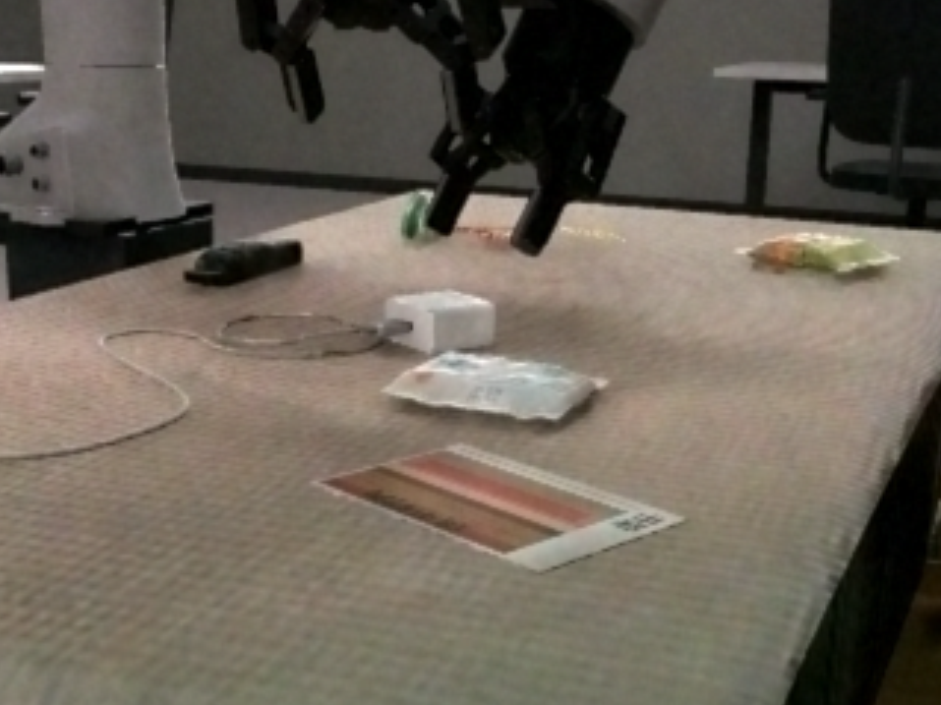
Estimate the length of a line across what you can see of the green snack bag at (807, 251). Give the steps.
Actual size ≈ 10.9 cm
Edge pixels: (755, 245), (887, 262)
Size in pixels = √((887 - 755)² + (262 - 245)²) = 133 px
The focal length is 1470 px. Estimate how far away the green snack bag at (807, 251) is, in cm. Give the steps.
Depth = focal length × actual size / size in pixels = 1470 × 10.9 / 133 = 120.5 cm
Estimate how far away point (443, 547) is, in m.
0.58
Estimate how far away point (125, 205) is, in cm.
134.9
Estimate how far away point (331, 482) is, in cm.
65.2
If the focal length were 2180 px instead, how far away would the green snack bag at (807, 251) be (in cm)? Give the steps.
Depth = focal length × actual size / size in pixels = 2180 × 10.9 / 133 = 178.7 cm
